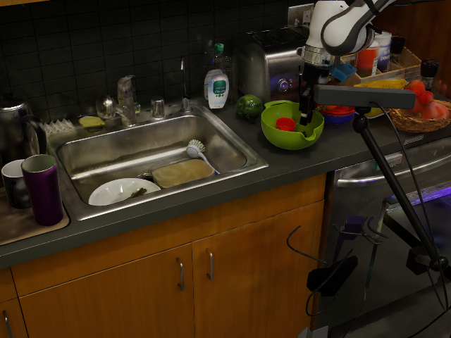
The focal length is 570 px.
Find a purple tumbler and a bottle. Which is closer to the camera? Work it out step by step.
Purple tumbler: pixel (40, 172), depth ≈ 129.4 cm
Bottle: pixel (220, 95), depth ≈ 186.9 cm
Comparison: 129.4 < 186.9
Closer to the camera: purple tumbler
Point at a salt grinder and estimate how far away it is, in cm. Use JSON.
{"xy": [425, 71], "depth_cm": 190.8}
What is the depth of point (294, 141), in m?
1.625
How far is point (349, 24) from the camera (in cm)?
141.4
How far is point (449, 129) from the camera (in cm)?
184.6
